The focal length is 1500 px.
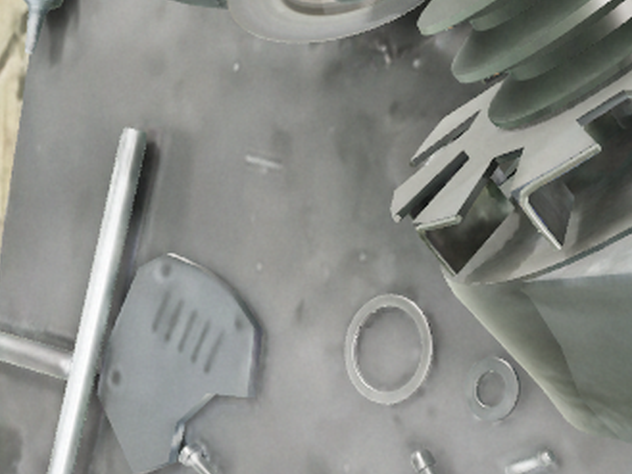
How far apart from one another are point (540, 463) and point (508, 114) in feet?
0.479

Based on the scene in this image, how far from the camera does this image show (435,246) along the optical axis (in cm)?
33.5

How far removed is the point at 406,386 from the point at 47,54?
238mm

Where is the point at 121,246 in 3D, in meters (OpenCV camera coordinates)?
(-0.075, 0.004, 0.575)

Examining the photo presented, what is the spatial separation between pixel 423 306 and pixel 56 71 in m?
0.217

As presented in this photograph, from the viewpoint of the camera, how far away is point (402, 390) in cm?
48.7

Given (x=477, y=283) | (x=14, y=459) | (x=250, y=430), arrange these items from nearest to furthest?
1. (x=477, y=283)
2. (x=250, y=430)
3. (x=14, y=459)

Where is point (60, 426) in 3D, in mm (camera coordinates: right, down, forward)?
(-99, 74, 574)

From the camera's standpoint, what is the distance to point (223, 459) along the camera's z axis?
53.9 cm

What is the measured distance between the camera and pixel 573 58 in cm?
32.6

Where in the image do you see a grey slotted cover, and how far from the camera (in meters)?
(162, 332), 0.559 meters

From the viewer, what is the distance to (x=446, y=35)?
496 mm

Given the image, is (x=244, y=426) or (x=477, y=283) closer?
(x=477, y=283)

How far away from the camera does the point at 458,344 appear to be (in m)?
0.478

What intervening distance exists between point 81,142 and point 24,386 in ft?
0.341

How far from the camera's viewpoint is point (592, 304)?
296 mm

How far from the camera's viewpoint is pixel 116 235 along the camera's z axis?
1.877 feet
